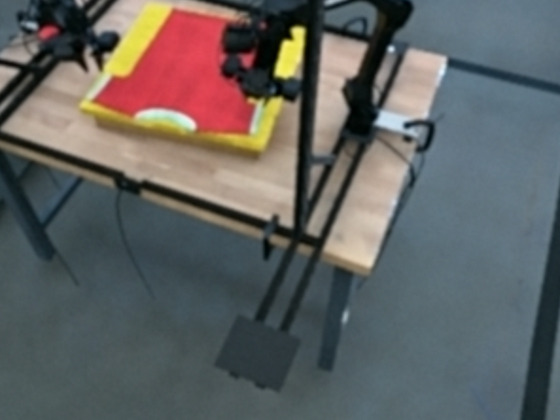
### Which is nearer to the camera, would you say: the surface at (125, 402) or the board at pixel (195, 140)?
The board at pixel (195, 140)

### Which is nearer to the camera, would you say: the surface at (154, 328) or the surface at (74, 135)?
The surface at (74, 135)

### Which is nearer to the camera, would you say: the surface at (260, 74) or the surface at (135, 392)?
The surface at (260, 74)

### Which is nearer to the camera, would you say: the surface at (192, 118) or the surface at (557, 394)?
The surface at (192, 118)

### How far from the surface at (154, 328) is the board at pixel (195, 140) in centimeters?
82 centimeters

